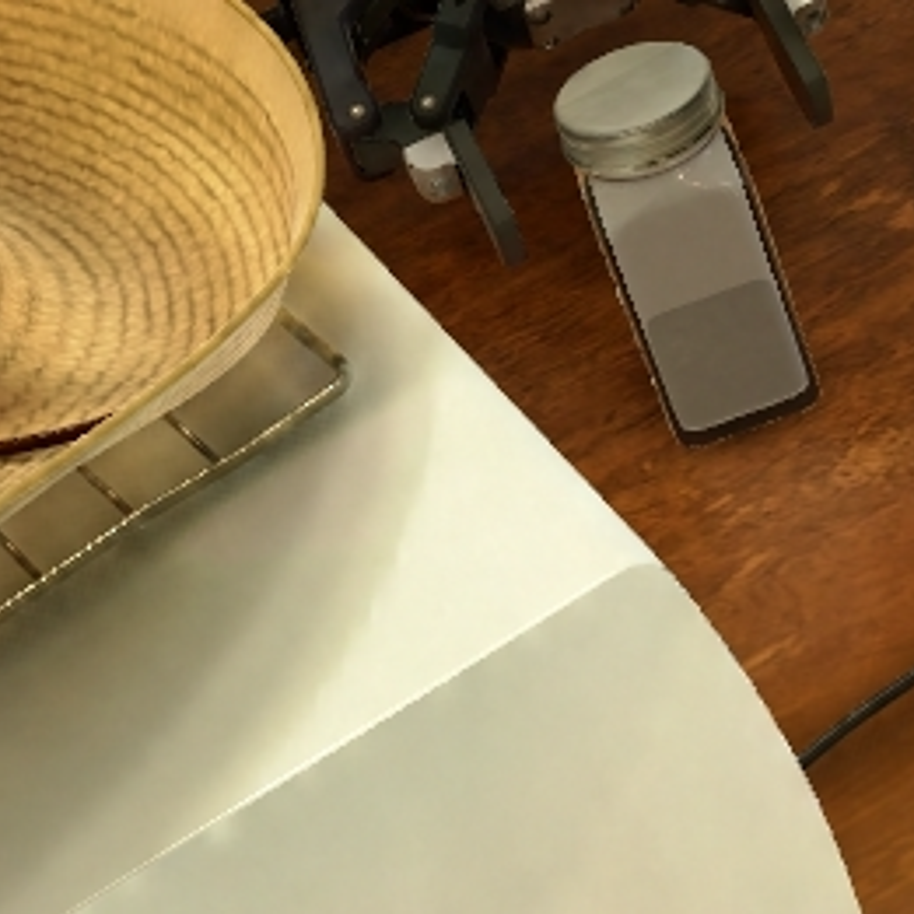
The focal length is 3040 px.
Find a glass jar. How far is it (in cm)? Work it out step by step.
Pixel: (744, 316)
Endpoints: (626, 312), (776, 259)
Span in pixels = √((776 - 626)² + (312 - 259)²) = 159 px
Physical span ≈ 4.2 cm
Distance = focal length · physical span / span in pixels = 3040 · 4.2 / 159 = 80.3 cm
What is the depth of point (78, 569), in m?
0.554
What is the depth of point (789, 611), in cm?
79.5
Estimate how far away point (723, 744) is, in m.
0.555
